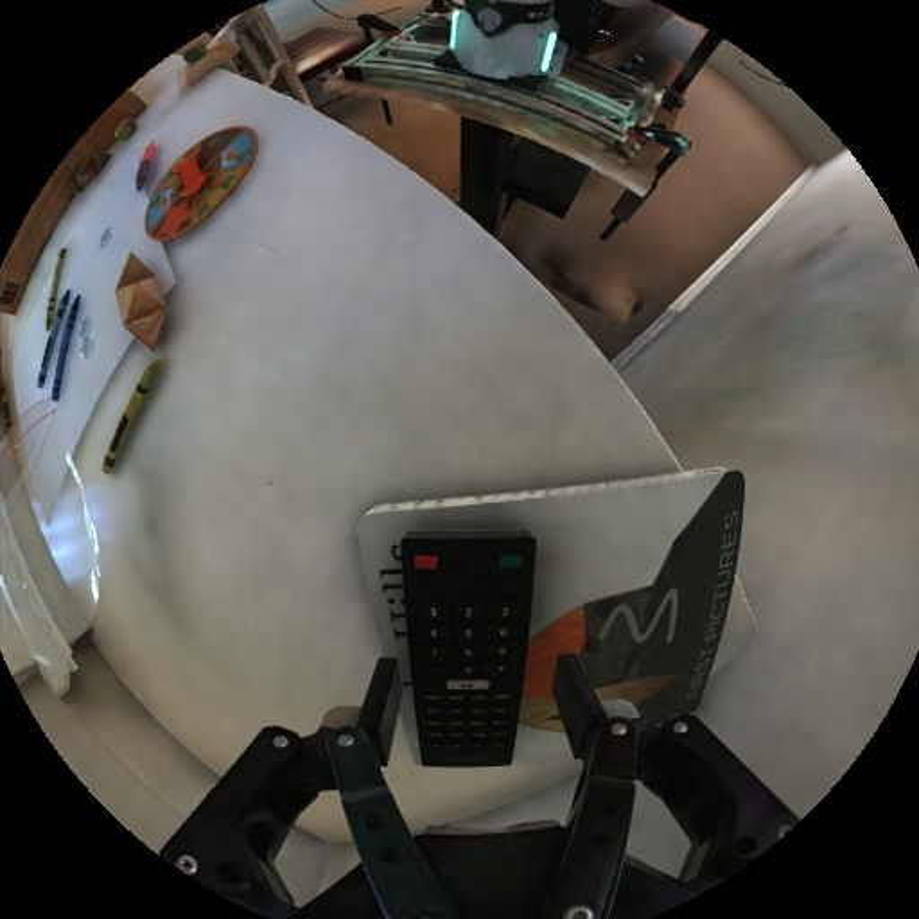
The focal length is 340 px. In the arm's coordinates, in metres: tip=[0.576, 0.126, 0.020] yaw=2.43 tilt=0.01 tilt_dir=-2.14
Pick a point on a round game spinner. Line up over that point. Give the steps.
Round game spinner: at (194, 194)
Spot straight below the gripper: (476, 662)
Offset right in the image: about -0.171 m
Offset up in the image: about 0.246 m
Image right, in the arm's axes = (cos(yaw), sin(yaw)) = (cos(2.43), sin(2.43)) = (-0.757, 0.653)
Image up, in the arm's axes = (-sin(yaw), cos(yaw)) = (-0.653, -0.757)
Move = offset right * image right + offset up * image up = -0.171 * (-0.757, 0.653) + 0.246 * (-0.653, -0.757) = (-0.031, -0.298) m
New position = tip + move = (0.576, 0.126) + (-0.031, -0.298) = (0.545, -0.172) m
Distance to move = sqrt((-0.031)^2 + (-0.298)^2) = 0.300 m
Lined up to begin with (within 0.02 m)? 0.300 >= 0.02, so no
